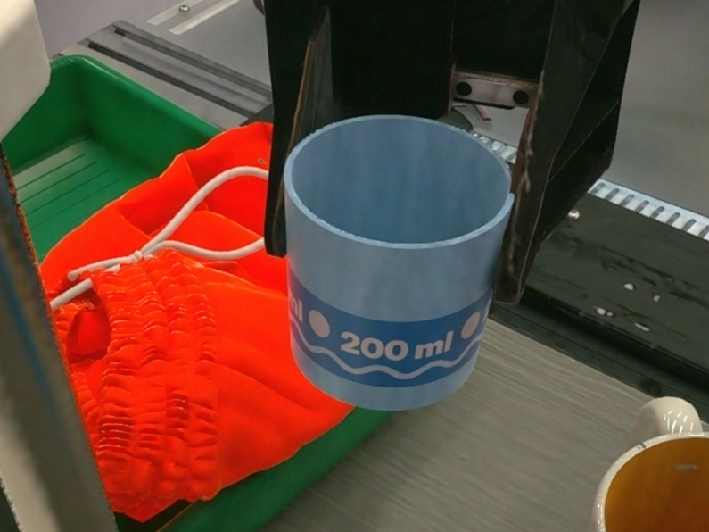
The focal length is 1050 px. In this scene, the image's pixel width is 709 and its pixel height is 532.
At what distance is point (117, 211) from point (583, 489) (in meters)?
0.30

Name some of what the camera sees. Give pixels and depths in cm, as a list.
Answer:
- blue cup (374, 343): 30.3 cm

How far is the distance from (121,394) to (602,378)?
0.930 ft

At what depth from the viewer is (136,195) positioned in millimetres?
603

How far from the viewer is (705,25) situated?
2.862 ft

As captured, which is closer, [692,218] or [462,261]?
[462,261]

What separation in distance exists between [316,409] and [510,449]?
133 mm

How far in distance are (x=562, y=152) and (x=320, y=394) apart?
19.3 cm

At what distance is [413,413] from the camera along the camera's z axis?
567 mm

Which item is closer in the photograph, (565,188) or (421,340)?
(421,340)

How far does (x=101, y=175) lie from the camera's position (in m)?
0.73

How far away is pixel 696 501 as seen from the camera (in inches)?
16.67

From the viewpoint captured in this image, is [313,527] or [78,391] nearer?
[78,391]

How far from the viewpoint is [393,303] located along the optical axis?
29.2 centimetres

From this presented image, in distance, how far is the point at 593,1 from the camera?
0.29 m

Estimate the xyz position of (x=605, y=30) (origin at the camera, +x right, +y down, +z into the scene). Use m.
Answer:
(0.071, -0.066, 0.296)

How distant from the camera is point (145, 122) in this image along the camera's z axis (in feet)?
2.31

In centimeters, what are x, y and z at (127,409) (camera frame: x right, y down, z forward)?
(-9.1, 5.7, 41.7)
